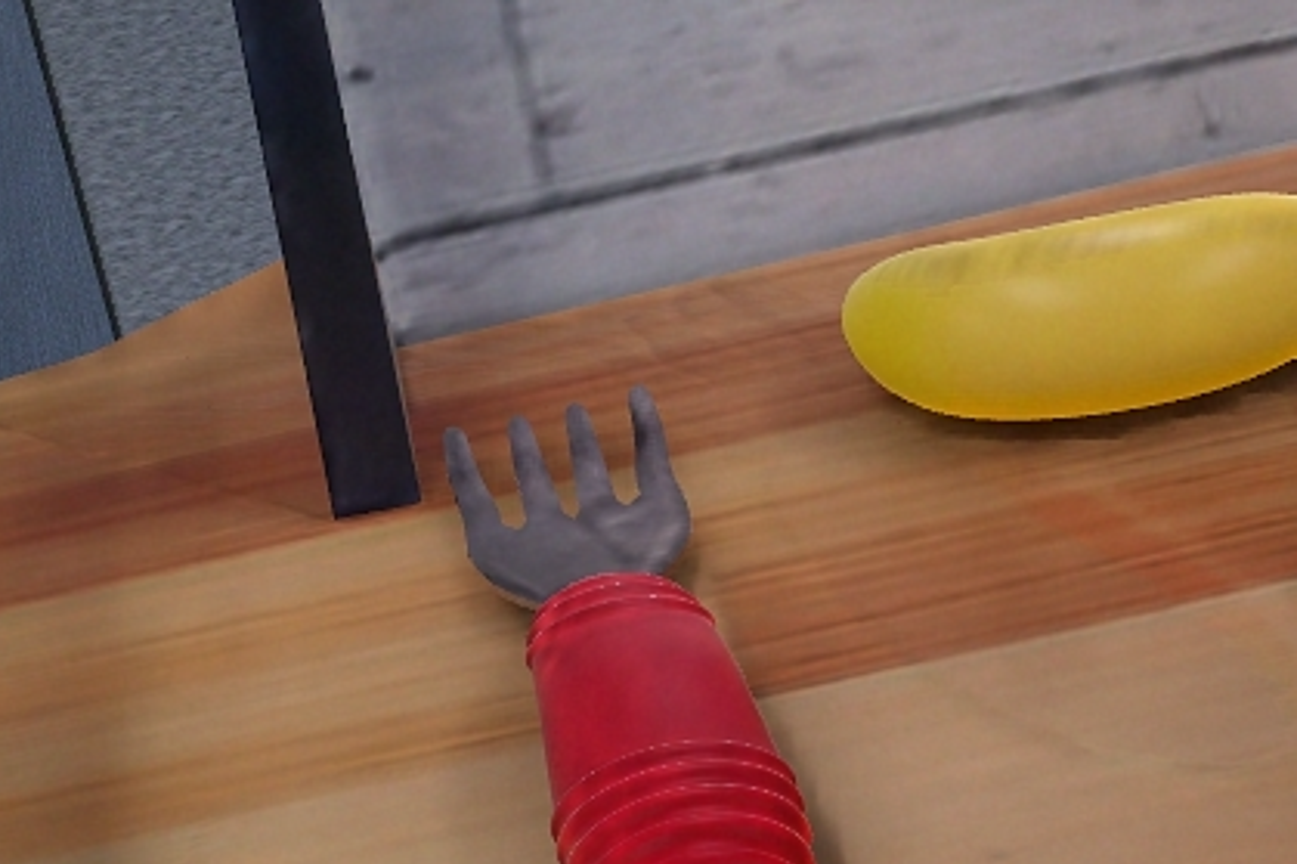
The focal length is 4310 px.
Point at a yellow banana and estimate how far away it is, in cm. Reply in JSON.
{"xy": [1224, 280], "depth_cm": 48.1}
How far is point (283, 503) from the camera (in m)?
0.518
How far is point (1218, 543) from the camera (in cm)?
46.2
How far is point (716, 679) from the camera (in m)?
0.427
